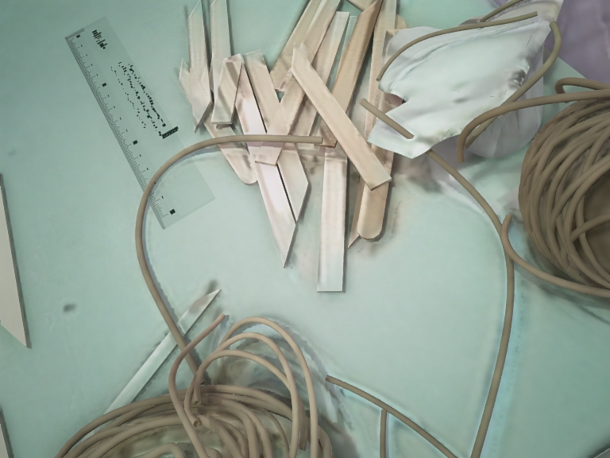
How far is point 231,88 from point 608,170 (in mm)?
172

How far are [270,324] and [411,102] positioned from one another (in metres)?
0.10

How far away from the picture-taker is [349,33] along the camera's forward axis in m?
0.27

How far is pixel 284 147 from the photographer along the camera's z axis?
0.24 metres

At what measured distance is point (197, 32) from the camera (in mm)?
294

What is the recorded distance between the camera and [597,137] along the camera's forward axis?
0.16 m

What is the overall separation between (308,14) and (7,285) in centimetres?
20.2

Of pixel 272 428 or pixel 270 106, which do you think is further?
pixel 270 106

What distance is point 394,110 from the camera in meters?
0.21

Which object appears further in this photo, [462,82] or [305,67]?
[305,67]

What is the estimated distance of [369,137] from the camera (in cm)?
20.6

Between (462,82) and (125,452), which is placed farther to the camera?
(462,82)

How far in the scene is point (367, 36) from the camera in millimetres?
264

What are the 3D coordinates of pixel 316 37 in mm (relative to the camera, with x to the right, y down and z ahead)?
(6, -100, 274)

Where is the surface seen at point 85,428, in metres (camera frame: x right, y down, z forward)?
(-0.079, 0.071, 0.188)

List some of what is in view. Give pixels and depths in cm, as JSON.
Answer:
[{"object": "clear plastic ruler", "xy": [108, 66], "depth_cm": 29.6}]

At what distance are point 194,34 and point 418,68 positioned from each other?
0.14 metres

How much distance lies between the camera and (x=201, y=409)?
181mm
